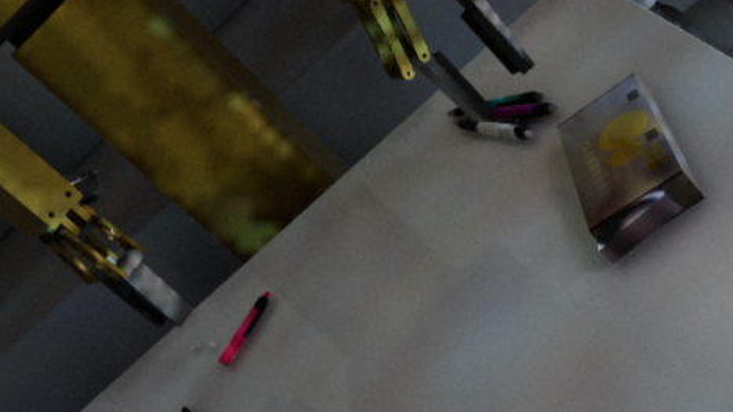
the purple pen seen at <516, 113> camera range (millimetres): 871
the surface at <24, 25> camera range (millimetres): 1134
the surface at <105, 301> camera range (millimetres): 1507
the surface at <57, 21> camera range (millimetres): 1128
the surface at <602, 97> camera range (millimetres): 750
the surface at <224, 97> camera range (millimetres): 1187
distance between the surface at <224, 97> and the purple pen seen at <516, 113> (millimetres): 434
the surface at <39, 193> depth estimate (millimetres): 837
